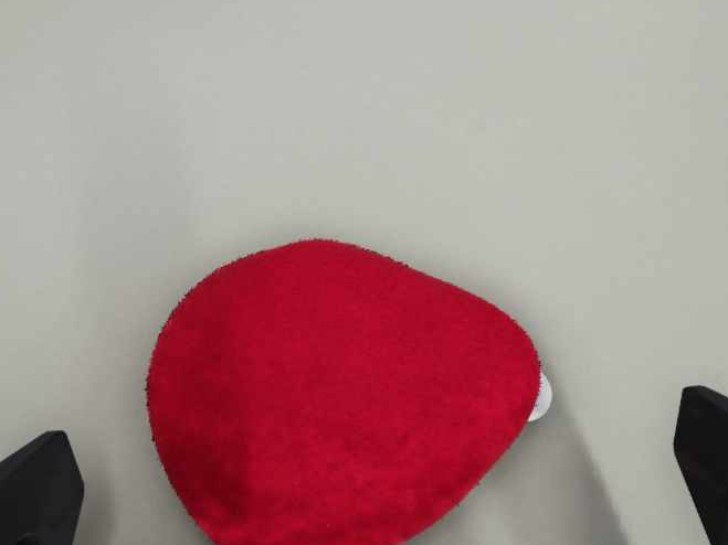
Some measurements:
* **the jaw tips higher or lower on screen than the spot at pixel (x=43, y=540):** higher
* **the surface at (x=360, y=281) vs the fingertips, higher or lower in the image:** higher
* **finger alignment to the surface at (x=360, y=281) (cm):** left: 0.1 / up: 1.4
